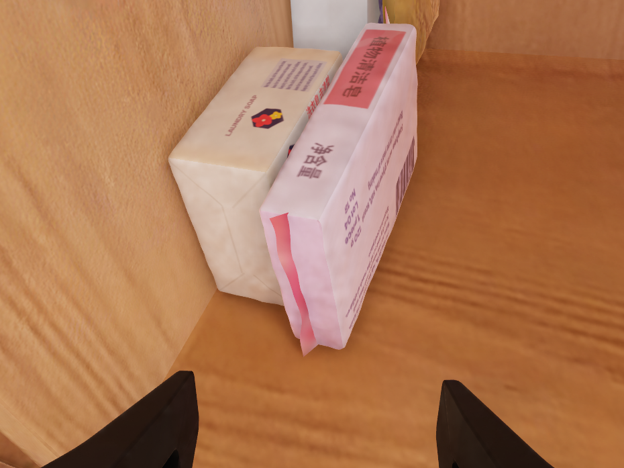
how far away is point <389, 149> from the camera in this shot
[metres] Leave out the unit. 0.218
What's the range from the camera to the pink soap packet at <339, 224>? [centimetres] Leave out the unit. 18.2
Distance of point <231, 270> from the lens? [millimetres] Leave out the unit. 224
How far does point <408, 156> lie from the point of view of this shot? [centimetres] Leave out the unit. 25.3
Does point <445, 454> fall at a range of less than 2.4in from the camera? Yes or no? No
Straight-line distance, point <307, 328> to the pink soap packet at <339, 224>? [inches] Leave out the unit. 1.8
